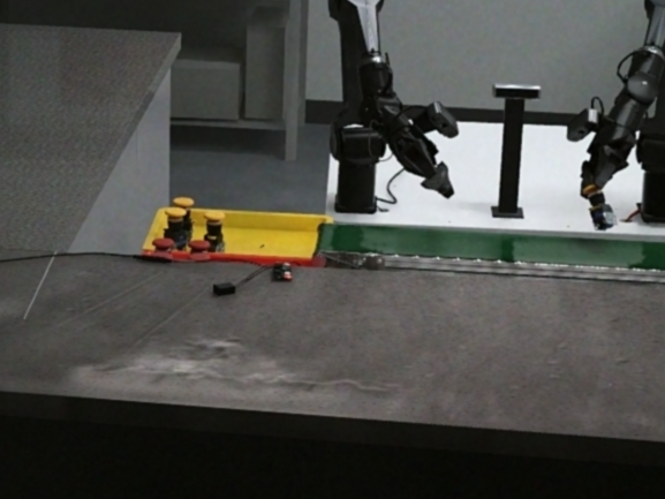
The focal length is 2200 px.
Give me the depth of point (x=340, y=406). (in m)
3.00m
Guess how far the conveyor near (x=581, y=271) is from the lens. (in m)
3.66m
Depth reading at point (x=489, y=240)? (in m)
3.76m
what depth is the yellow button near (x=604, y=213) at
(in m)
3.71m
Please report the distance between the lens and point (x=141, y=339). (in m)
3.20m
Quick one: point (x=175, y=327) nearer the lens than point (x=53, y=52)?
yes
I'd like to know the distance between the conveyor near (x=581, y=271) and the yellow button near (x=604, y=213). (in m)
0.11m
